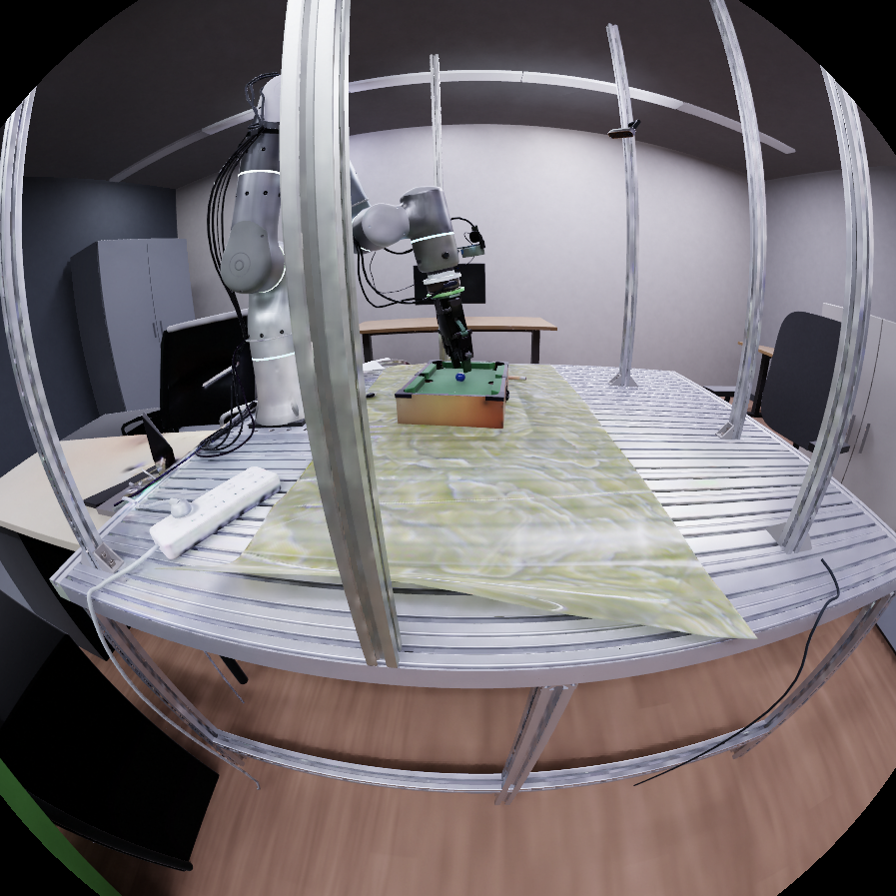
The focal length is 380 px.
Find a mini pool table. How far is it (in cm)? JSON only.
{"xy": [472, 396], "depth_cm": 77.7}
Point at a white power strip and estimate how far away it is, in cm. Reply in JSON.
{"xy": [246, 495], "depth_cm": 53.5}
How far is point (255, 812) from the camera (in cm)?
59.4
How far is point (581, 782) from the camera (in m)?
0.556
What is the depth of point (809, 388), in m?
1.011
